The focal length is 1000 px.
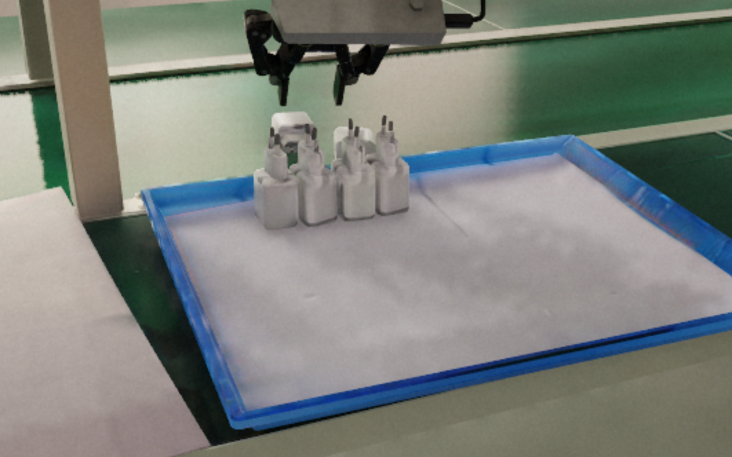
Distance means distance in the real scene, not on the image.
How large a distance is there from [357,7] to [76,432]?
0.405m

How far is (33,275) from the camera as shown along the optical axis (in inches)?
30.26

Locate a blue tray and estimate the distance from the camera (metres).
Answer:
[689, 229], 0.825 metres

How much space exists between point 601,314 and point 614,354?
0.048 m

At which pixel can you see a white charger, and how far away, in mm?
[399,186], 859 mm

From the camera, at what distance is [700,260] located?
79.0 centimetres

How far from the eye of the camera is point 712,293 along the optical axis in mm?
746

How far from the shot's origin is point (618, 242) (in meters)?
0.825

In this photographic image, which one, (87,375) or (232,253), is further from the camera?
(232,253)

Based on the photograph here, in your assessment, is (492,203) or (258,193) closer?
(258,193)

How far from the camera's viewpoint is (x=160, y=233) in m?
0.785

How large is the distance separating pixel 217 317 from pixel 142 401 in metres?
0.104

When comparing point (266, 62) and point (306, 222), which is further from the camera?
point (266, 62)

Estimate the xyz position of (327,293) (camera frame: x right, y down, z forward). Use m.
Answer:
(-0.029, 0.049, 0.742)

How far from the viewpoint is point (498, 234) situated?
2.746 feet

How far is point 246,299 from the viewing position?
2.407 feet

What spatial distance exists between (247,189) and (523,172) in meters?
0.267

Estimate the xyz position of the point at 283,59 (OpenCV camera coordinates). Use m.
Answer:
(-0.077, -0.157, 0.937)

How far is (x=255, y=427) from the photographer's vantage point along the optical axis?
0.594 meters
